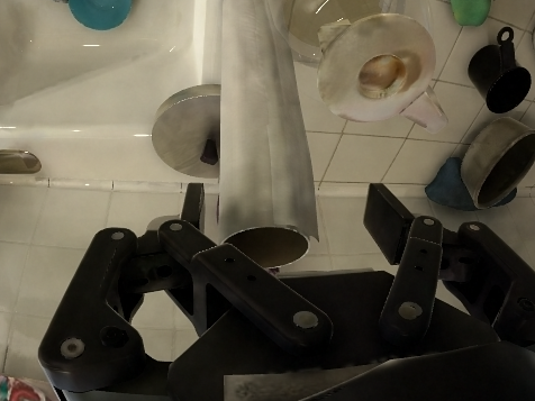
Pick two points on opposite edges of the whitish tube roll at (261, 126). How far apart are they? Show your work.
Actual span ≈ 4.9 cm
Edge pixels: (220, 126), (304, 126)
Span in pixels = 304 - 220 = 84 px
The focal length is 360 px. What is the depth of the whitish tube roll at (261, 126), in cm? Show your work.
Distance from the camera = focal length * actual span / span in pixels = 360 * 4.9 / 84 = 21.0 cm
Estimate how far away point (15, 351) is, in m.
0.380
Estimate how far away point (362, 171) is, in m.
0.564
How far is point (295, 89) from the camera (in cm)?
23.4
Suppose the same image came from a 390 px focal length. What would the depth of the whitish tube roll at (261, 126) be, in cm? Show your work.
Distance from the camera = focal length * actual span / span in pixels = 390 * 4.9 / 84 = 22.8 cm
